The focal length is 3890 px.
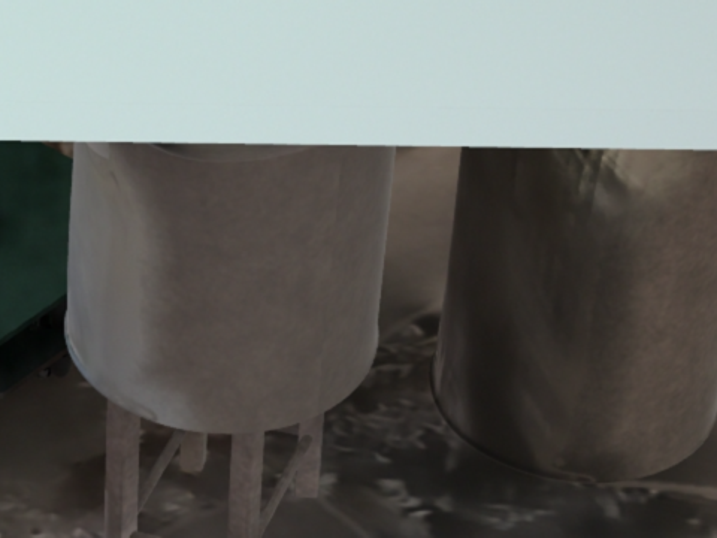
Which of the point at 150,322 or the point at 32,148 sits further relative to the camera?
the point at 32,148

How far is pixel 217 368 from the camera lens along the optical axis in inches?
173.79

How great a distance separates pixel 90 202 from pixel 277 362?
0.280 m

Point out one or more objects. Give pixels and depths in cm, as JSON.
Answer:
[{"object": "cylindrical drum", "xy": [227, 319], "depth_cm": 437.0}]

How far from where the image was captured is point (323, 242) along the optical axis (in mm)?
4346

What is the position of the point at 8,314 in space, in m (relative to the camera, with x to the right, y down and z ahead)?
(-0.428, 0.056, 4.750)

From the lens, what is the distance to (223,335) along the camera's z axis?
14.386 ft

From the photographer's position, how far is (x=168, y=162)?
4.247 meters

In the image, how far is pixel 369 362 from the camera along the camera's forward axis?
4.575 m

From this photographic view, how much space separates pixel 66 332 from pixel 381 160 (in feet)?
1.555

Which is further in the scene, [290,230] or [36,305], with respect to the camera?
[36,305]

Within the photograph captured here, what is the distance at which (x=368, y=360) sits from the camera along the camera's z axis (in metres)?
4.569

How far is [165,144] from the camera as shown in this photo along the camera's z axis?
420.2 centimetres

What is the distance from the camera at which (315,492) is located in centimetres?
488.8

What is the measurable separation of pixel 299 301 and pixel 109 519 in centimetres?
43.1

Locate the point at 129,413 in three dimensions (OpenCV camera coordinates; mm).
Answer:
(-267, 168, 4526)

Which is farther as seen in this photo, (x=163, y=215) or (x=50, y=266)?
(x=50, y=266)

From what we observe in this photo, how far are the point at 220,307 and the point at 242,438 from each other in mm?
206
